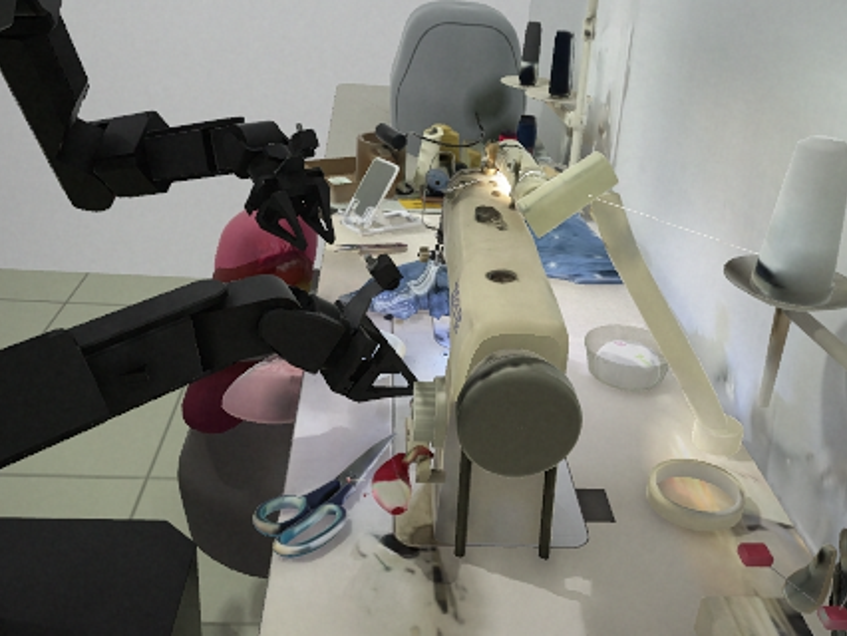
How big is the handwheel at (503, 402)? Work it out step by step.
Actual size ≈ 10.0 cm
Opposite edges: (471, 370), (561, 460)
Size in the image = √((561 − 471)² + (460 − 370)²) = 127 px
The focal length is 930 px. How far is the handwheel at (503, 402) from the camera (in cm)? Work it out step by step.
Depth = focal length × actual size ÷ size in the image = 930 × 10.0 ÷ 127 = 73.2 cm
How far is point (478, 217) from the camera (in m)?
0.949
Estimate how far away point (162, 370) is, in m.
0.829
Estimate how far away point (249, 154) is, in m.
1.228
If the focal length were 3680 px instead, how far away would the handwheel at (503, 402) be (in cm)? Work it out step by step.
Depth = focal length × actual size ÷ size in the image = 3680 × 10.0 ÷ 127 = 289.8 cm
